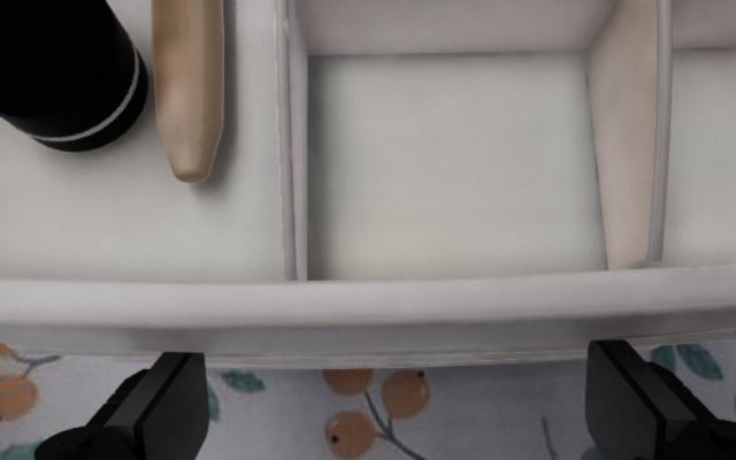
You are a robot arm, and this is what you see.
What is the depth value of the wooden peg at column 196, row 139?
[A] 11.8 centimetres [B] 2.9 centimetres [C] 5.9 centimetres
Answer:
[A] 11.8 centimetres
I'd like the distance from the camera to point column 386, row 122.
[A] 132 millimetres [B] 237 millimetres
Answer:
[A] 132 millimetres
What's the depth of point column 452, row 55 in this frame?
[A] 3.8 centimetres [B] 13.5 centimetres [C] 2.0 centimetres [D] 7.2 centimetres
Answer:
[B] 13.5 centimetres
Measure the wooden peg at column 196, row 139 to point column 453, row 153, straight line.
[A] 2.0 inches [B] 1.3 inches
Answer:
[A] 2.0 inches
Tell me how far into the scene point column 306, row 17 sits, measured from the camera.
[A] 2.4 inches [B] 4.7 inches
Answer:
[B] 4.7 inches
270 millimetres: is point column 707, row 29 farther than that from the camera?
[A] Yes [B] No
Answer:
[B] No
